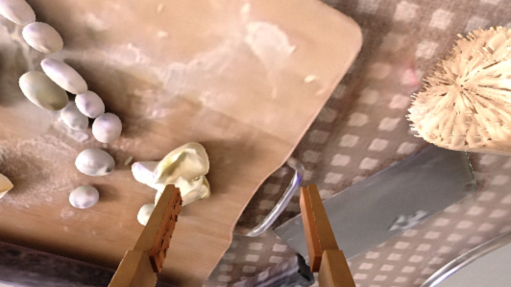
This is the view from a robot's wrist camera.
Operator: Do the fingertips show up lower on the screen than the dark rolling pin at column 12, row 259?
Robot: No
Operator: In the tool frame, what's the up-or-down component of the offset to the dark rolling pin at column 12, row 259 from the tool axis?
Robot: Down 3.6 in
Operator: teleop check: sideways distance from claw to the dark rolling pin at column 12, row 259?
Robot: Left 7.1 in
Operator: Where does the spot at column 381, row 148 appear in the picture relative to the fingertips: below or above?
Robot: Above
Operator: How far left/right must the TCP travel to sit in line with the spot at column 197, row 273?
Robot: Left 1.9 in
